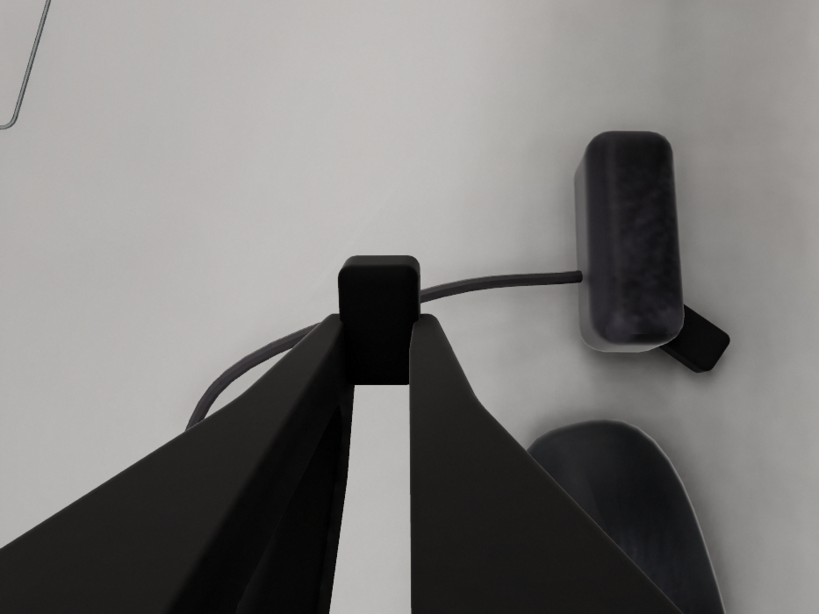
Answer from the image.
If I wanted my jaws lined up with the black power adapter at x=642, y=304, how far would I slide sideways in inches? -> 2.8 inches right
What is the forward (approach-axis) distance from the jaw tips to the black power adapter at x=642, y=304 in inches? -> approximately 3.5 inches
